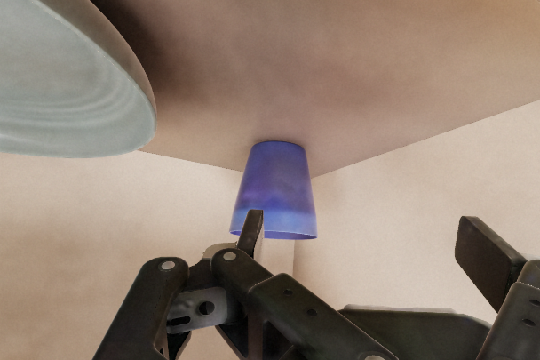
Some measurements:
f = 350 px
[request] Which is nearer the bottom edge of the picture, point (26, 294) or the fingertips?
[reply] point (26, 294)
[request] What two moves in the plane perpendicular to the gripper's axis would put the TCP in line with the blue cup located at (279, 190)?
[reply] left 4.1cm, down 2.8cm
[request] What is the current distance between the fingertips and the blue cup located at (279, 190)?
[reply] about 11.6cm
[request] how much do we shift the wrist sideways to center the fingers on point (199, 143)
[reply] left 12.0cm
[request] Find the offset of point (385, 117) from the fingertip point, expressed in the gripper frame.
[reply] right 3.5cm, up 3.4cm, forward 9.4cm
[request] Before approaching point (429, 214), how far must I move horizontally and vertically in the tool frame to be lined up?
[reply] right 7.2cm, down 3.8cm
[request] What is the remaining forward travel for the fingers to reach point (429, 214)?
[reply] about 8.8cm
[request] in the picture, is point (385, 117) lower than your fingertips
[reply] no
